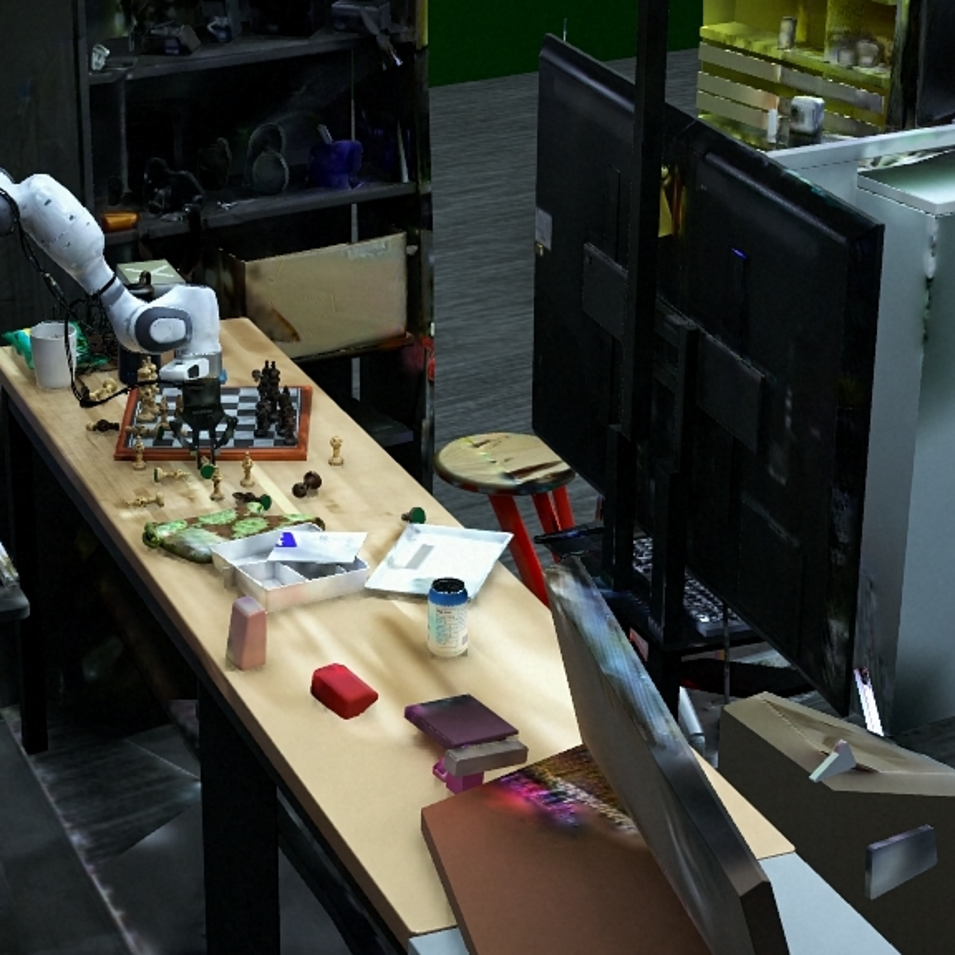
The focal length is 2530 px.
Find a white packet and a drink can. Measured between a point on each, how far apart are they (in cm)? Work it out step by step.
White packet: pixel (317, 544), depth: about 446.0 cm
Drink can: pixel (451, 597), depth: about 411.9 cm
Offset in the image plane: about 24.6 cm
Depth offset = 446.0 - 411.9 = 34.1 cm
Total distance = sqrt(offset in the image plane^2 + depth offset^2) = sqrt(24.6^2 + 34.1^2) = 42.0 cm
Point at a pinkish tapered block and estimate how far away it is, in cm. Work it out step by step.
Location: (239, 644)
Edges: (246, 596), (246, 669)
Apparent size = 669 - 596 = 73 px
Actual size: about 11.8 cm
Depth = focal length * actual size / apparent size = 2530 * 11.8 / 73 = 409.0 cm
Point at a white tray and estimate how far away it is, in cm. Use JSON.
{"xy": [478, 551], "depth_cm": 455.0}
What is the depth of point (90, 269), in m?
4.78
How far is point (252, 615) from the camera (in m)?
4.08
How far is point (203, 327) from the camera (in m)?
4.80
